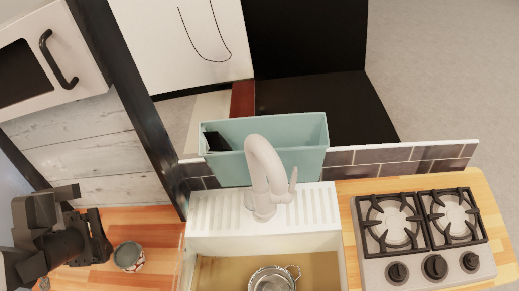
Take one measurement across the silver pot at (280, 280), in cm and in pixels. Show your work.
True size ≈ 9.9 cm
Edge pixels: (247, 286), (296, 285)
Size in pixels = √((296 - 247)² + (286 - 285)²) = 49 px
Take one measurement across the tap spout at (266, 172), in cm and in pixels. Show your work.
True size ≈ 8.7 cm
Edge pixels: (258, 134), (272, 194)
Size in pixels = √((272 - 258)² + (194 - 134)²) = 62 px
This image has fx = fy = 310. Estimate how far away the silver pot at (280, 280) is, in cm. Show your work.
Distance = focal length · true size / size in pixels = 310 · 9.9 / 49 = 62.6 cm
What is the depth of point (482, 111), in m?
1.332
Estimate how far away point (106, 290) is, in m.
0.576
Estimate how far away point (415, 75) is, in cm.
160.8
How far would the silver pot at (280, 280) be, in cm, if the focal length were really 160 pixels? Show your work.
Distance = focal length · true size / size in pixels = 160 · 9.9 / 49 = 32.3 cm
